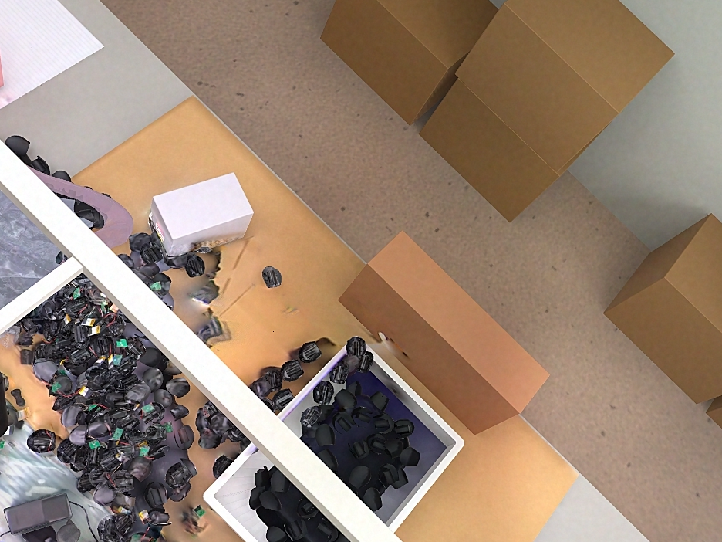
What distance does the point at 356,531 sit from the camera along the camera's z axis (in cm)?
104.0

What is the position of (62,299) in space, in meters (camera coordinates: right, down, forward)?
(-0.714, 0.069, 1.981)

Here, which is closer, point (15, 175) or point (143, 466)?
point (15, 175)

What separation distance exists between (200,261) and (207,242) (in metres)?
0.06

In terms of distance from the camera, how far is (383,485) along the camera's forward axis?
2091mm

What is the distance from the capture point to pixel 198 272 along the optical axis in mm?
2182

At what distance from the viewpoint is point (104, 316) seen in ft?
6.66

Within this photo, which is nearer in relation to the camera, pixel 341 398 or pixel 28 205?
pixel 28 205

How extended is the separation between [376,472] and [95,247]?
1221mm

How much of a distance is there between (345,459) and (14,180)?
1244 millimetres

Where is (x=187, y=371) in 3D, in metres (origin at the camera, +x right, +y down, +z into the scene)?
(-0.224, 0.129, 1.061)

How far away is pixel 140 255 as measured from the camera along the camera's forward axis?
2.14 metres

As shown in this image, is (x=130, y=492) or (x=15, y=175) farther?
(x=130, y=492)

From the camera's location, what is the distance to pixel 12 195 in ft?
3.53

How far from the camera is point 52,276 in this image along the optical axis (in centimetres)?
104.9

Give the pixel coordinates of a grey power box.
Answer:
(29, 521)

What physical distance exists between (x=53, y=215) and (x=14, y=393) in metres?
1.03

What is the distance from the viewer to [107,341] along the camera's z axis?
6.432ft
